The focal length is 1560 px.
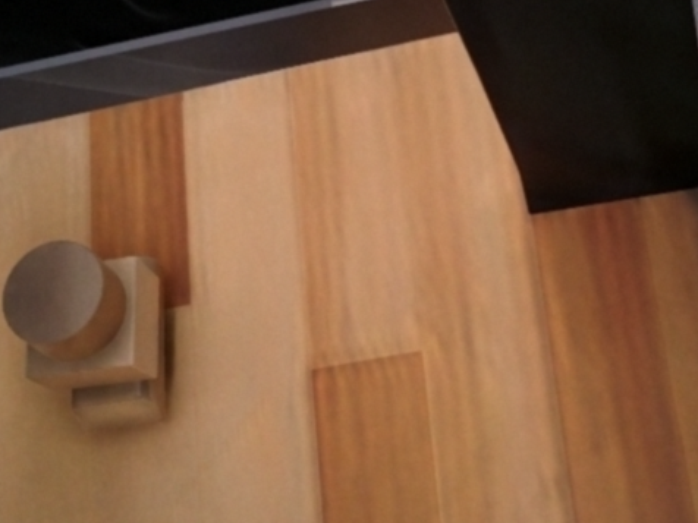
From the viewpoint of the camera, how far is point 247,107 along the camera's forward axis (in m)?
0.43

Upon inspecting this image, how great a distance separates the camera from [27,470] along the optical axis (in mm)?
408

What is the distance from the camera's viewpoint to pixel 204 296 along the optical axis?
41.2cm

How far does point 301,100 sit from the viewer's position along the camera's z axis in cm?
42.7

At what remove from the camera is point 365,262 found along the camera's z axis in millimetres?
403

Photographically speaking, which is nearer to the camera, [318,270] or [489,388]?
[489,388]

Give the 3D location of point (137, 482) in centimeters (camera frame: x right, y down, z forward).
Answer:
(-5.4, 5.7, 39.8)

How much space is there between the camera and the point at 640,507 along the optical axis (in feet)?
1.18

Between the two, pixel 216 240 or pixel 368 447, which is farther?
pixel 216 240

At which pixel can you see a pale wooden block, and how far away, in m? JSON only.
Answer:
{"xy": [109, 365], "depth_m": 0.382}

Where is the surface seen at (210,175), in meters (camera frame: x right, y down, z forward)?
(-0.038, -0.024, 0.426)

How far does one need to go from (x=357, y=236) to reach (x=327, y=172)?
0.070 ft

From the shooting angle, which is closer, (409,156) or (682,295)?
(682,295)

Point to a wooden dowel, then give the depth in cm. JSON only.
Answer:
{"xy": [57, 283], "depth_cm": 37.7}

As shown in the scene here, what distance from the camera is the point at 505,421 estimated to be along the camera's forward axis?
37.7 centimetres

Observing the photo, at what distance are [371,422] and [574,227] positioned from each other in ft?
0.23

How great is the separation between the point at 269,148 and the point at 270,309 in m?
0.05

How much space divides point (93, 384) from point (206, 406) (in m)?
0.03

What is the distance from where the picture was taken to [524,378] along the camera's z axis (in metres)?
0.38
